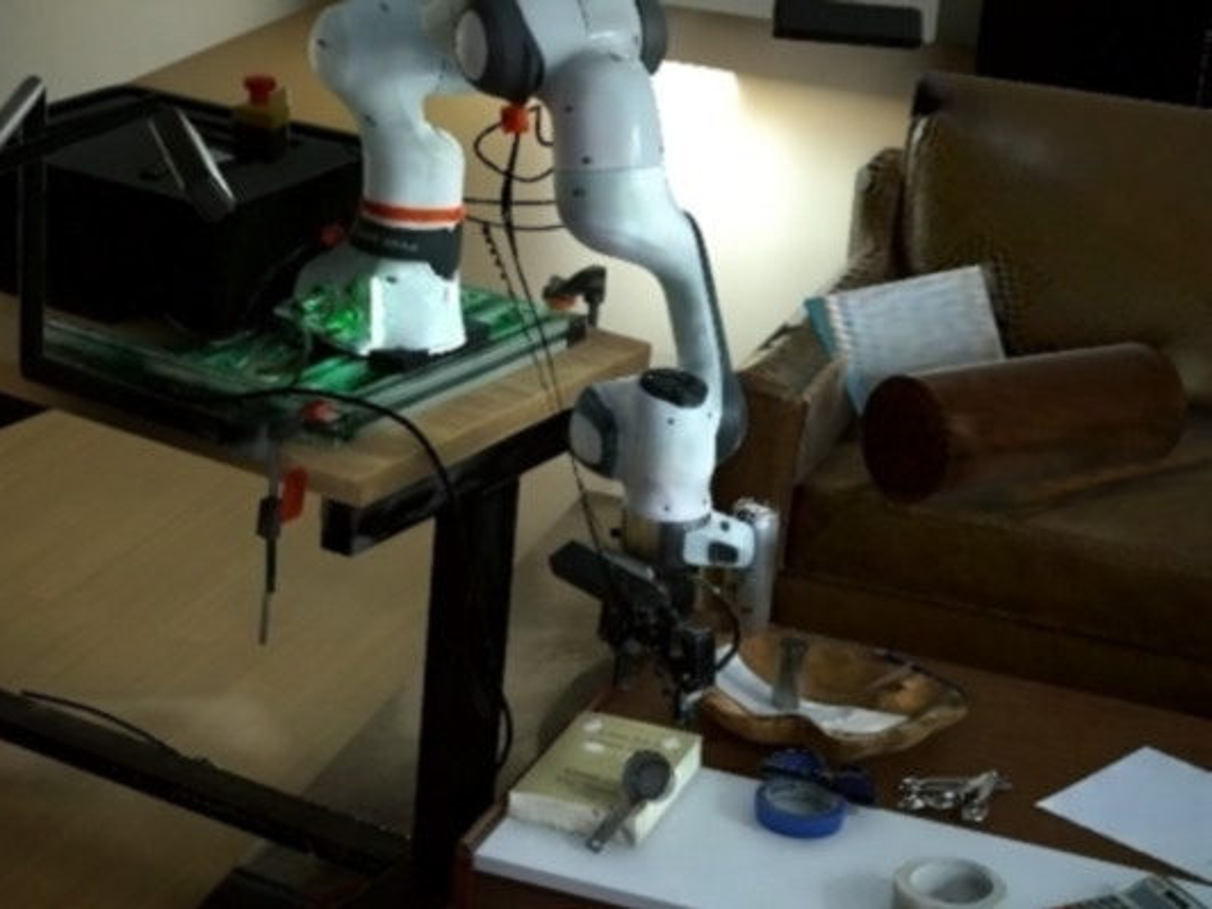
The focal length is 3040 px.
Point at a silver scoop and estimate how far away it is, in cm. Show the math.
Pixel: (643, 766)
Endpoints: (594, 831), (667, 758)
Apparent size = sqrt((667 - 594)^2 + (831 - 758)^2) = 103 px
True size: about 10.7 cm
Depth = focal length * true size / apparent size = 3040 * 10.7 / 103 = 315.8 cm
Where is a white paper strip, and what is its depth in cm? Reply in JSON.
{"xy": [844, 714], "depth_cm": 336.9}
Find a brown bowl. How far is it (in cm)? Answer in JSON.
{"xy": [864, 686], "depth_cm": 340.4}
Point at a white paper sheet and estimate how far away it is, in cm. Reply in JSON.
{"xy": [1151, 816], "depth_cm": 320.8}
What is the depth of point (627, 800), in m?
3.074
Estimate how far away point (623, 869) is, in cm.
303.6
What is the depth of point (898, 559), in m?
4.040
